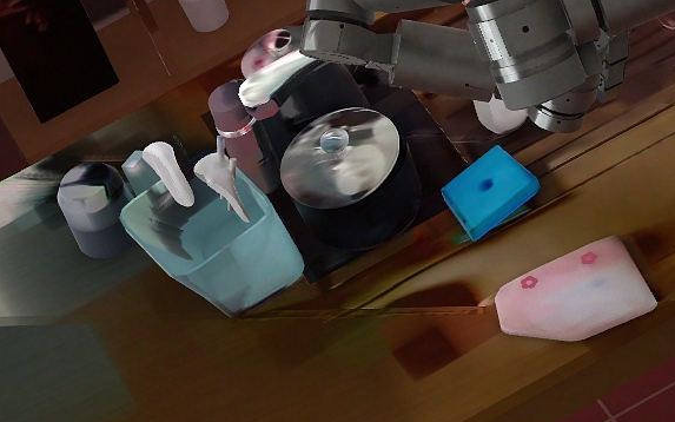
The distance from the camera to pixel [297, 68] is 2.92 metres.
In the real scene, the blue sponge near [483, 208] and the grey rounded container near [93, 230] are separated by 0.50 metres, point to point.
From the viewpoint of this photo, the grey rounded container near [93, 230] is 3.01 metres away.
